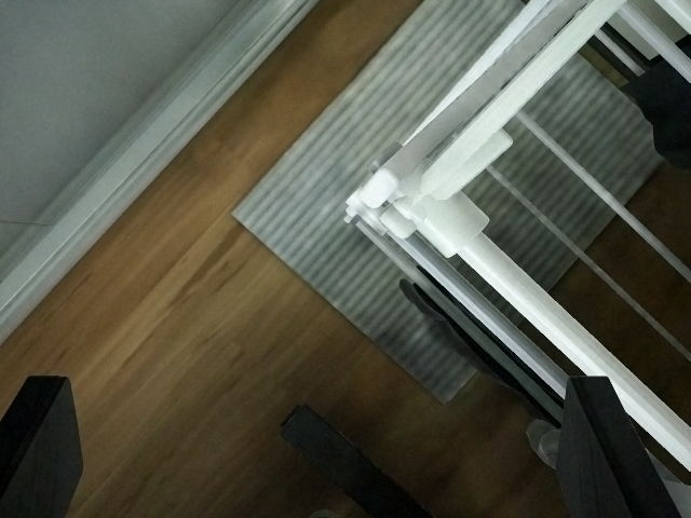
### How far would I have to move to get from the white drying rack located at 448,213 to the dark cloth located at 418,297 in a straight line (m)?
Roughly 0.753 m.

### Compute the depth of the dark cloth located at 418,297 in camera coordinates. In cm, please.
About 104.1 cm from the camera.

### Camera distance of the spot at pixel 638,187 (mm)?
Roughly 1327 mm.

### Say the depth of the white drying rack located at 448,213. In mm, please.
Somewhere near 293 mm.

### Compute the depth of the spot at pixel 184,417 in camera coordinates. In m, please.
Maybe 1.348 m.

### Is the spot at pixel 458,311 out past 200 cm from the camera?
no

